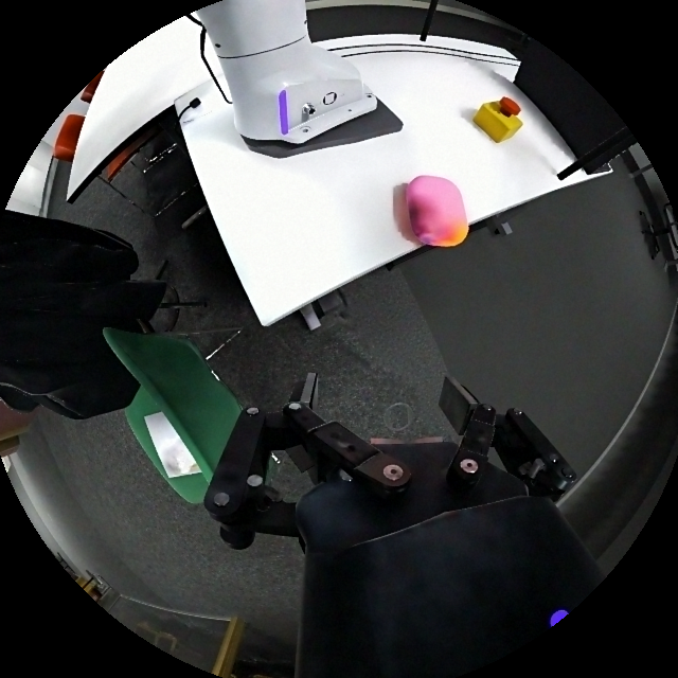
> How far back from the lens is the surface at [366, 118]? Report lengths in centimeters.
27.6 centimetres
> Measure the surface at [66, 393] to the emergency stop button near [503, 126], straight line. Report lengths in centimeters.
102.8 centimetres
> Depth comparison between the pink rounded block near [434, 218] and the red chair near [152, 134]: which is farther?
The red chair
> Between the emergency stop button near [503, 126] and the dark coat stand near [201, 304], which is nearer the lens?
The emergency stop button
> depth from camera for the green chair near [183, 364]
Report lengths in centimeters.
46.4 centimetres
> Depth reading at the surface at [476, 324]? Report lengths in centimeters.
105.7 centimetres
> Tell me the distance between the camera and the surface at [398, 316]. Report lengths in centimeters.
105.1 centimetres
